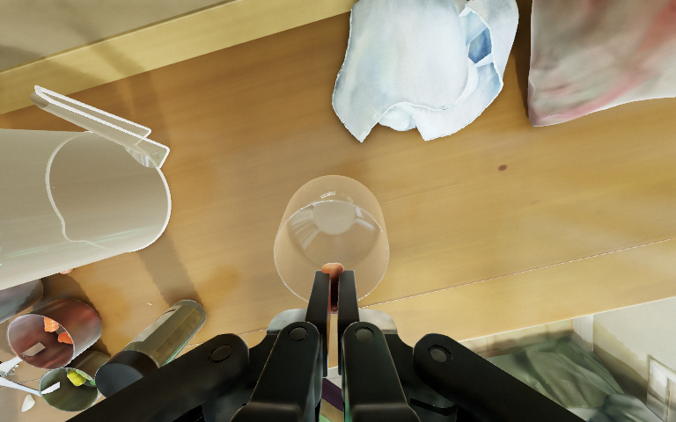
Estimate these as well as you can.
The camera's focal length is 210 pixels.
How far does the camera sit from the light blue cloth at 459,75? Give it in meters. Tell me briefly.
Close to 0.197 m.
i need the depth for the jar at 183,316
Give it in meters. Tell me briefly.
The jar at 183,316 sits about 0.235 m away.
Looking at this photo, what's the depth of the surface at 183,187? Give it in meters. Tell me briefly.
0.230 m, roughly.
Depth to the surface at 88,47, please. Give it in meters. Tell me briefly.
It's roughly 0.164 m from the lens.
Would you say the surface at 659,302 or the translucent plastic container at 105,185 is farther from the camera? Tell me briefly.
Looks like the surface at 659,302.
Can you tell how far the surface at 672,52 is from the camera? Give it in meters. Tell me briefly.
That's 0.115 m.
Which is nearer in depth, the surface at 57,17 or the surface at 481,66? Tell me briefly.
The surface at 57,17 is closer.
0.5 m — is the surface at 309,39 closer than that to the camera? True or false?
True.
